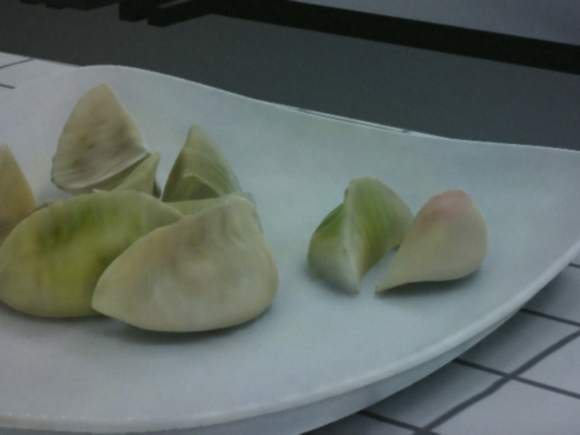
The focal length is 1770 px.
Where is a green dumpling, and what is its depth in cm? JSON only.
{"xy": [352, 233], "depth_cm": 47.5}
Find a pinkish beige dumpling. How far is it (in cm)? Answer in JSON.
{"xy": [444, 244], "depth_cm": 46.8}
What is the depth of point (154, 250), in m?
0.441
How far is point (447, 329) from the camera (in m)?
0.451
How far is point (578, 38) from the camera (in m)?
0.851
